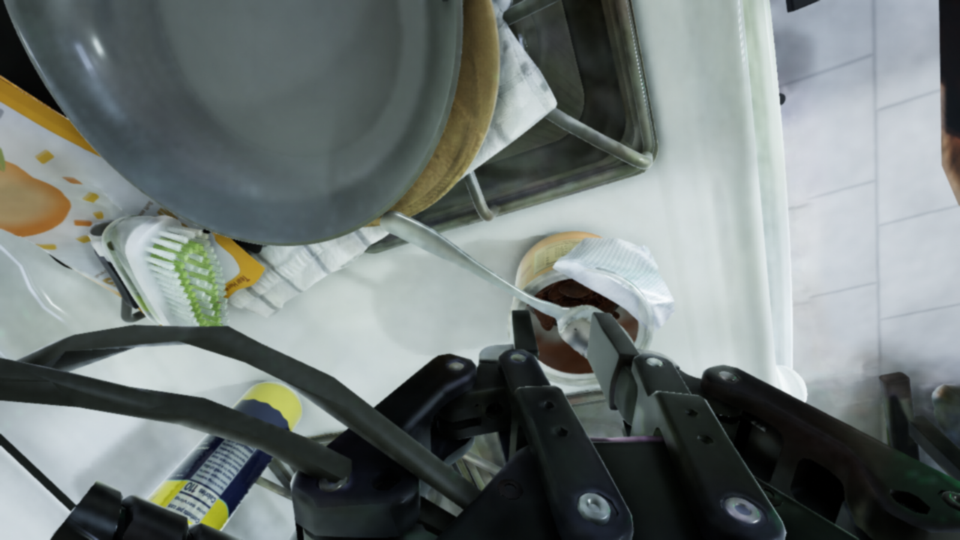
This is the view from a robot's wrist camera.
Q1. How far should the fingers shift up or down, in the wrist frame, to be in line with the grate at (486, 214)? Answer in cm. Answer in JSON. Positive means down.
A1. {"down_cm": -3.4}

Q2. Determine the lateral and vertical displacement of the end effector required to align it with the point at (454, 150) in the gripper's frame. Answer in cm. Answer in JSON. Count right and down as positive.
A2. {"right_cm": -4.6, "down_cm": -7.3}

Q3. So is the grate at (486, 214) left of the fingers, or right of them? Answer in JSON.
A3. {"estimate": "left"}

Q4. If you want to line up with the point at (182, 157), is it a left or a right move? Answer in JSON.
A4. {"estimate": "left"}

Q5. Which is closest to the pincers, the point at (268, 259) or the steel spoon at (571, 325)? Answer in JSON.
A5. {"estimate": "steel spoon"}

